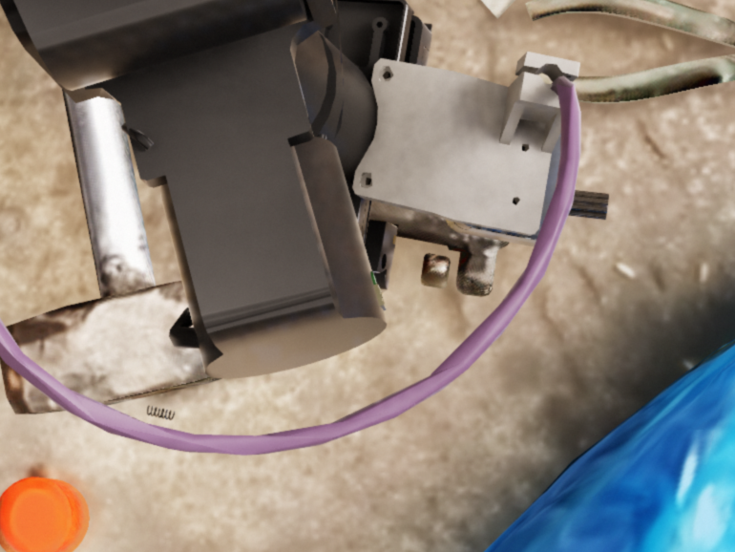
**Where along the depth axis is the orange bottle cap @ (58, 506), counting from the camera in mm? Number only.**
571

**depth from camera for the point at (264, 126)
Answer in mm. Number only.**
363

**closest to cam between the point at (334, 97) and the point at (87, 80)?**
point at (87, 80)

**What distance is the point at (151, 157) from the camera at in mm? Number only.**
365

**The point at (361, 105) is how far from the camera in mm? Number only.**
464

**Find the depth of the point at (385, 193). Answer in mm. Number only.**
472

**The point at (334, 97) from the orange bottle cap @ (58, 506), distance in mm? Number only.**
243

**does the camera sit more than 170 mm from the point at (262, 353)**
yes

